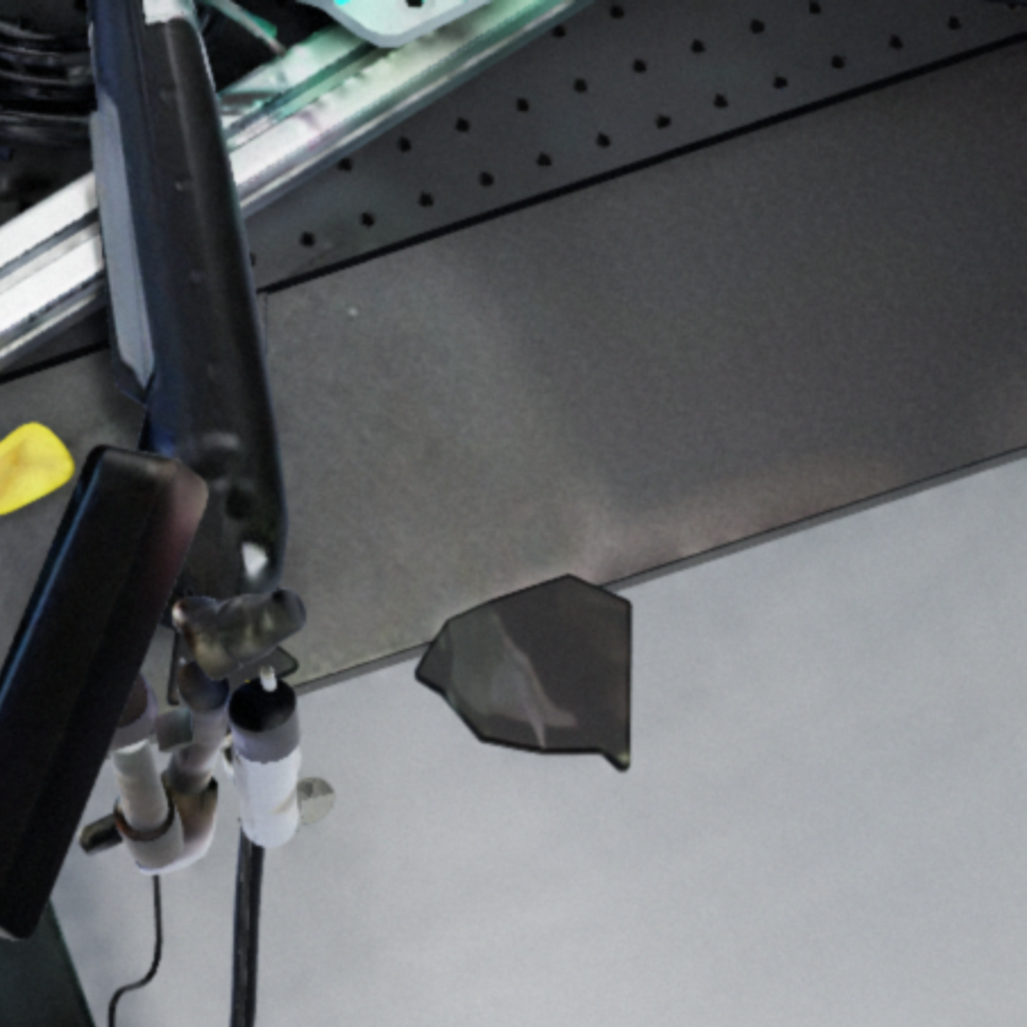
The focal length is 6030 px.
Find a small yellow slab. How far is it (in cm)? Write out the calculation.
Position in the image: (1, 481)
Edge pixels: (2, 442), (36, 498)
Span in the image = √((36 - 2)² + (498 - 442)²) = 66 px
Real span ≈ 2.6 cm
Depth = focal length × real span / span in the image = 6030 × 2.6 / 66 = 237.5 cm
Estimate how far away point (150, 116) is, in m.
2.346
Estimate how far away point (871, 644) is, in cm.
311.5
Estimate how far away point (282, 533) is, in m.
2.365
